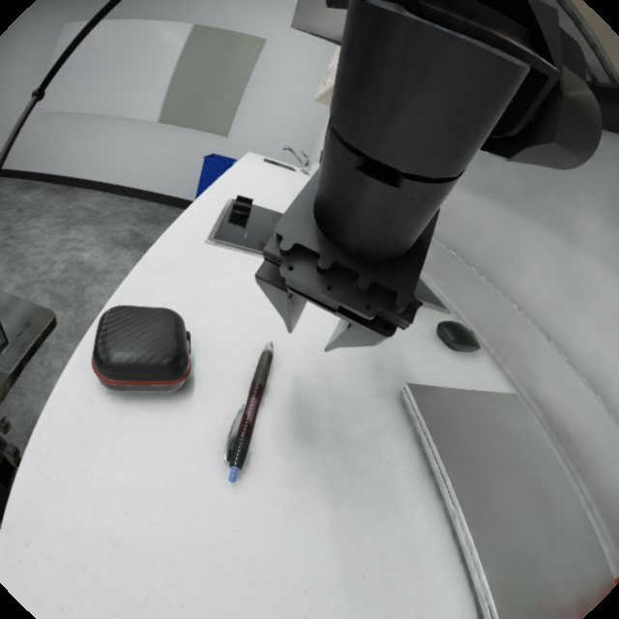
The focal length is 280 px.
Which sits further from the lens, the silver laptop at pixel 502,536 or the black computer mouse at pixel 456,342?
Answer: the black computer mouse
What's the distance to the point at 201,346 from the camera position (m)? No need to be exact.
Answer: 0.23 metres
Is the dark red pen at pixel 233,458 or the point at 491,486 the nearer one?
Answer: the dark red pen at pixel 233,458
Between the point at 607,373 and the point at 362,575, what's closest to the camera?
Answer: the point at 362,575
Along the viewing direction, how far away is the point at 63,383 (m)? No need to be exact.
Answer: 0.14 metres
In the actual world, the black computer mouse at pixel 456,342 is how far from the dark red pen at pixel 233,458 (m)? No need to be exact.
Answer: 0.37 metres
